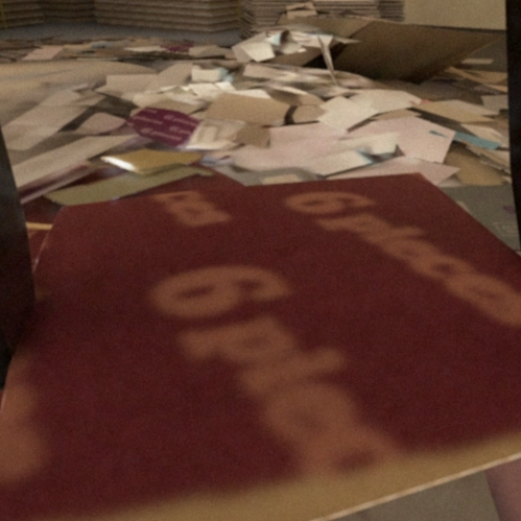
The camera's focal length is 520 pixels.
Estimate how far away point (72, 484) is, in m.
0.042
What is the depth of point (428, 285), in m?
0.075
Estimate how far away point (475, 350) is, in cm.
6.2
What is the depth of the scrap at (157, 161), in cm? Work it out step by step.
Physical span ≈ 8.3 cm
Edge pixels: (105, 161), (197, 161)
Apparent span = 197 - 105 = 92 px
Depth = focal length * physical span / apparent span = 520 * 8.3 / 92 = 46.9 cm
